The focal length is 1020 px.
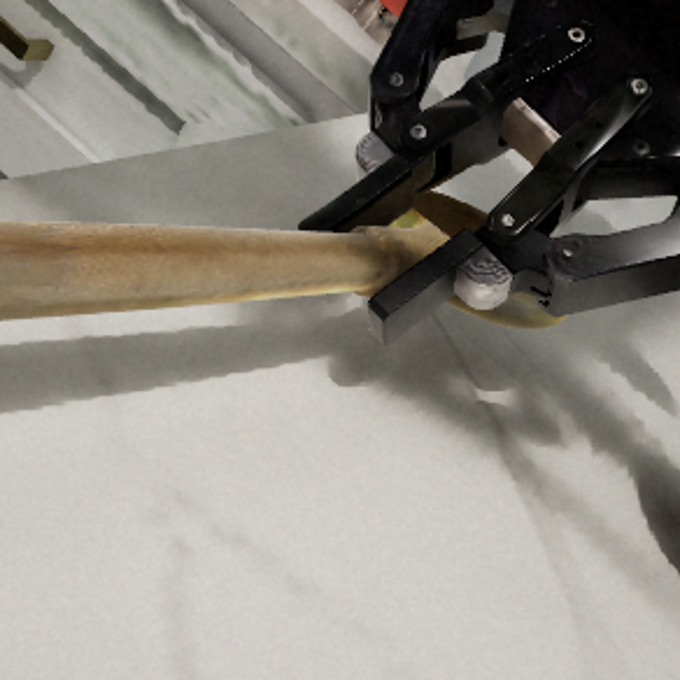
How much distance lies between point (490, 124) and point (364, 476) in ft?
0.366

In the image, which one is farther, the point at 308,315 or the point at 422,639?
the point at 308,315

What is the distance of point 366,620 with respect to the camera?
0.759 ft

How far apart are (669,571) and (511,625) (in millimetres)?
106

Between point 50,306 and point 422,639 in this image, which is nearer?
point 50,306

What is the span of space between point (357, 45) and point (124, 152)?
194 mm

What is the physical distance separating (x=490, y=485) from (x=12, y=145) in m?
0.546

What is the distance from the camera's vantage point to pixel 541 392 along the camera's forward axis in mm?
394

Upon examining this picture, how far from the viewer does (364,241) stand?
0.919ft

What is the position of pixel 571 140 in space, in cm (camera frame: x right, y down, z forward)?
(6.6, -5.6, 28.7)

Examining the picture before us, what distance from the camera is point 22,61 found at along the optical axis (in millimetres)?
736

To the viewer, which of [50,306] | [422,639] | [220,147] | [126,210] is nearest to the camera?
[50,306]

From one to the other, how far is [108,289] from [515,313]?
16.1 cm

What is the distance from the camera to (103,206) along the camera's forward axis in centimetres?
29.9

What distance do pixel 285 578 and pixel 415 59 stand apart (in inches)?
6.35

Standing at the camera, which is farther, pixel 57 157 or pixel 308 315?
pixel 57 157

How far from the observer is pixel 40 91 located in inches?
29.01

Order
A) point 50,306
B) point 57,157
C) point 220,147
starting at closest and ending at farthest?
1. point 50,306
2. point 220,147
3. point 57,157

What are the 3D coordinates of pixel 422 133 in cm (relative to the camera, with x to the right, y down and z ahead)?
(2.4, -5.9, 29.5)

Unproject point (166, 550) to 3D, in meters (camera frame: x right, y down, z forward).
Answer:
(-0.035, 0.043, 0.211)

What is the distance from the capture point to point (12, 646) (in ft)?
0.569

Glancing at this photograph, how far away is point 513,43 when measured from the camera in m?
0.309

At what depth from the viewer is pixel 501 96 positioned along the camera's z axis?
0.965 ft
